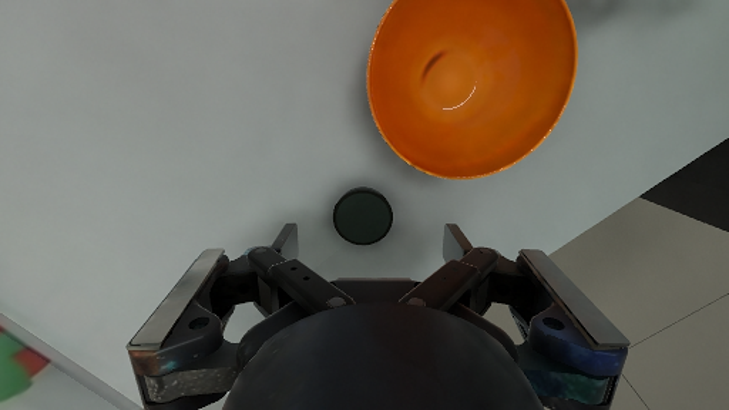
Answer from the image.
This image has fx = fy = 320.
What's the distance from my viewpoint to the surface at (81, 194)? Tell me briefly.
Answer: The depth is 253 mm.
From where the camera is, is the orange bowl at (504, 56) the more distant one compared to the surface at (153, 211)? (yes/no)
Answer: no
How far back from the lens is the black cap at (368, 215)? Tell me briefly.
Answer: Roughly 247 mm from the viewpoint.
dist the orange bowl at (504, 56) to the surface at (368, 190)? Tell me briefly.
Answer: Around 126 mm.
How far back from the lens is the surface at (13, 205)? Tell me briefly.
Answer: The camera is 256 mm from the surface at (13, 205).
